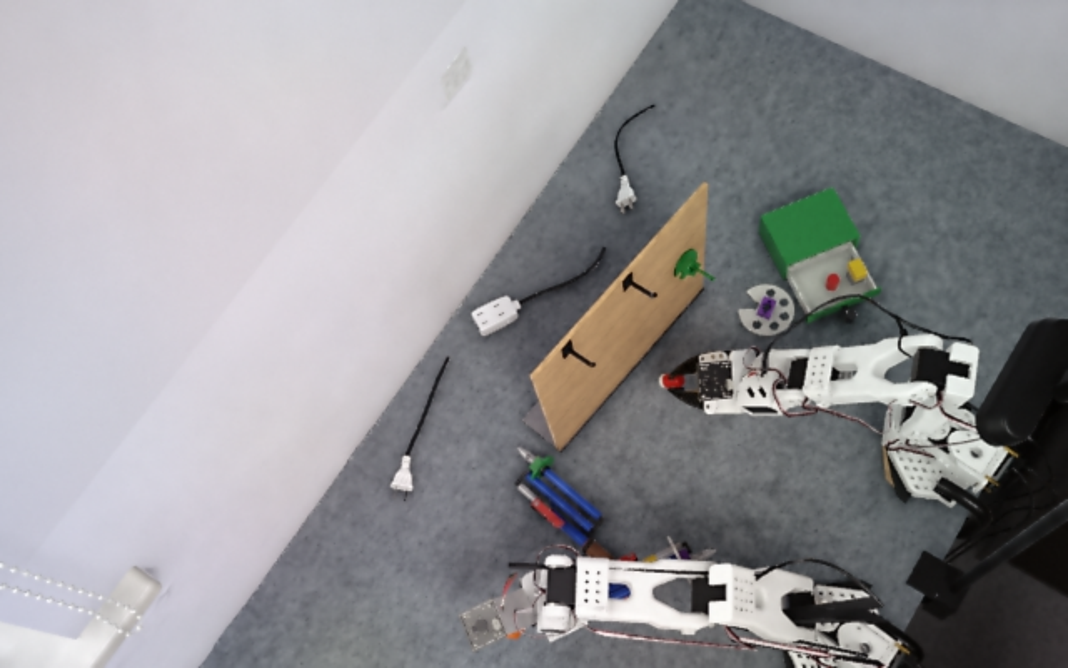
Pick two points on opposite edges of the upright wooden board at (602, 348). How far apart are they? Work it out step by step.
Actual size ≈ 30.3 cm
Endpoints: (532, 429), (705, 232)
Size in the image = √((705 - 532)² + (429 - 232)²) = 262 px
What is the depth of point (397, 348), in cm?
128.8
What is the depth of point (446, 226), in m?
1.235
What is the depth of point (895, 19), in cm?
137.0
